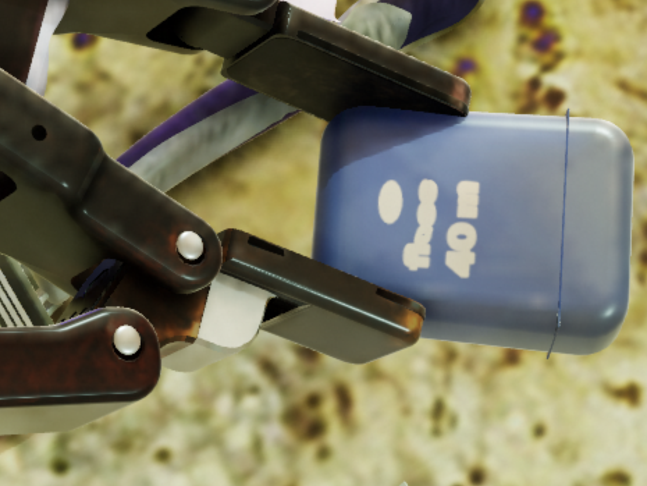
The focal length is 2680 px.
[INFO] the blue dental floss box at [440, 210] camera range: 44 centimeters
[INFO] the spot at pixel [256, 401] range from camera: 53 centimeters
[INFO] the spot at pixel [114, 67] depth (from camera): 56 centimeters
